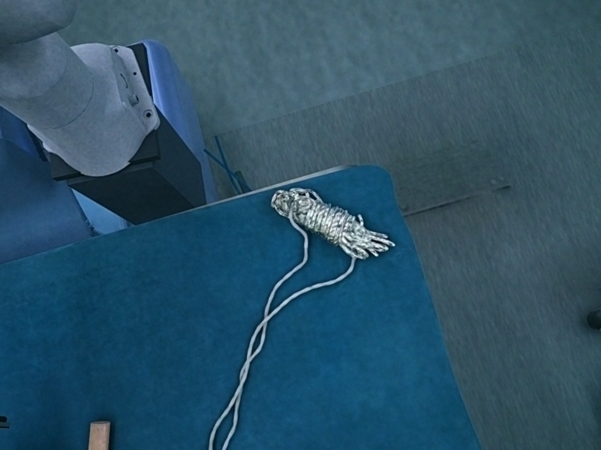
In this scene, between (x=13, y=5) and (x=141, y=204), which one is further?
(x=141, y=204)

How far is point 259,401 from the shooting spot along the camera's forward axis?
0.697 m

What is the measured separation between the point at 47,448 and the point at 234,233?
0.396 m

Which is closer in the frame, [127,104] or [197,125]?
[127,104]

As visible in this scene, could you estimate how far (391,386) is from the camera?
688 millimetres

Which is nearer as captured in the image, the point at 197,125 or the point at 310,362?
the point at 310,362

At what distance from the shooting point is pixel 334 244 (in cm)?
71.2

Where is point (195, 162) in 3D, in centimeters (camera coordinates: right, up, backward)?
(-23.1, 13.6, -111.0)

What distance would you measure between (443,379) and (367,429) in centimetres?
12.2

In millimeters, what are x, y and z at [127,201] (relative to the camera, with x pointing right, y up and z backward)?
(-314, 42, -922)

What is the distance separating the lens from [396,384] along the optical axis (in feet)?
2.256

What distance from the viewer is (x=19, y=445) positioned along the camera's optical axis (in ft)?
2.329

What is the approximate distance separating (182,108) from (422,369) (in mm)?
884

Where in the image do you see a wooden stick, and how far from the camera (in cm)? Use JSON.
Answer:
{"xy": [102, 438], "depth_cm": 68.1}

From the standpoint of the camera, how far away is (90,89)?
2.161 feet

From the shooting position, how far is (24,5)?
448mm

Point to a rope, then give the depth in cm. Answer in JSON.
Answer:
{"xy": [331, 221], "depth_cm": 70.1}

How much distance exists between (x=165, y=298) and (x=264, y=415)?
0.218 meters

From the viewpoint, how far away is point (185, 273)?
74.8cm
